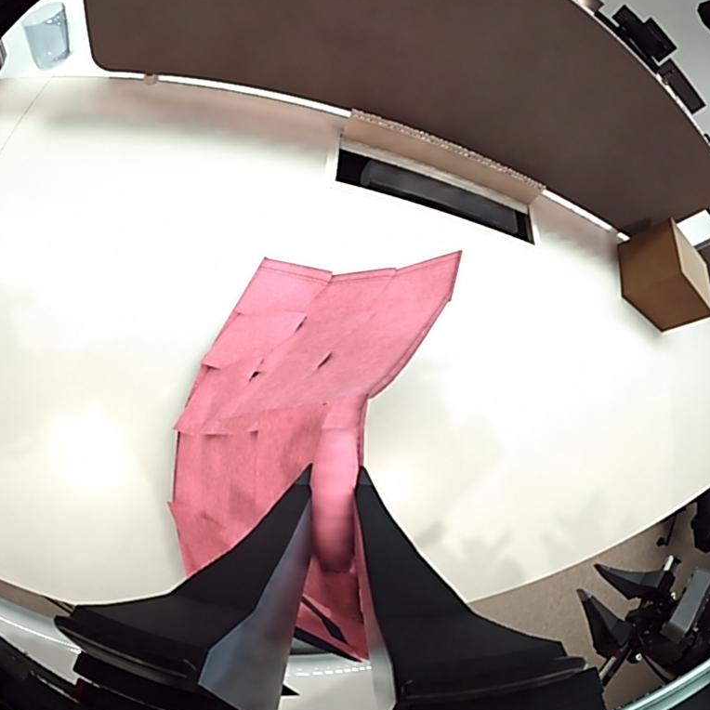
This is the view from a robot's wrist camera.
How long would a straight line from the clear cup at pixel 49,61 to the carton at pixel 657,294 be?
123.8 cm

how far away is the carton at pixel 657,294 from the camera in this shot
59.1 cm

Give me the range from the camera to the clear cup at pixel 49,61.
30.2 cm

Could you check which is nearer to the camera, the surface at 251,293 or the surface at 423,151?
The surface at 251,293

